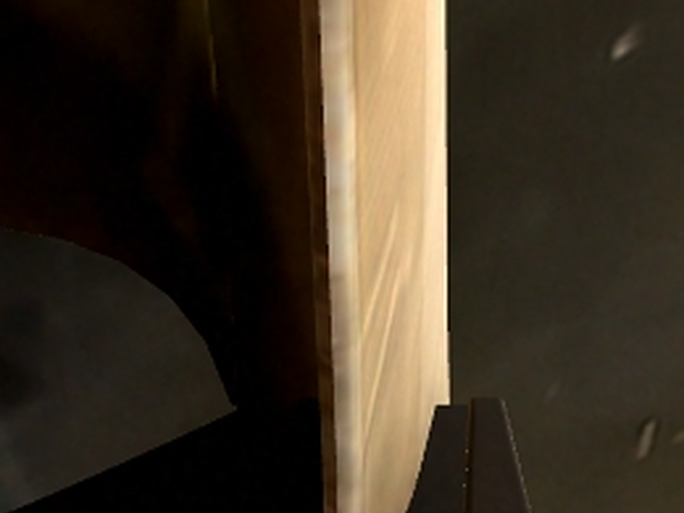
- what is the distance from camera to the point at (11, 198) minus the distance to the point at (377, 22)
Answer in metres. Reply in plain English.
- The range offset of the point at (11, 198) beyond the point at (377, 22) is 0.527 meters.
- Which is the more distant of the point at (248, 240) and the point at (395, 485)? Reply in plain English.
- Comparing the point at (395, 485) and the point at (248, 240), the more distant object is the point at (248, 240).
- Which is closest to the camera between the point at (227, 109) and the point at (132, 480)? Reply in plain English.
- Measured from the camera, the closer of the point at (227, 109) and the point at (132, 480) is the point at (227, 109).
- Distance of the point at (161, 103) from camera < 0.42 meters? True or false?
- false
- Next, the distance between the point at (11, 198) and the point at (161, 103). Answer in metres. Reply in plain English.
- Between the point at (11, 198) and the point at (161, 103), the distance is 0.122 meters.
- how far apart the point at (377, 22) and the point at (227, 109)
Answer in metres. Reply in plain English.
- The point at (227, 109) lies at a distance from the point at (377, 22) of about 0.365 meters.
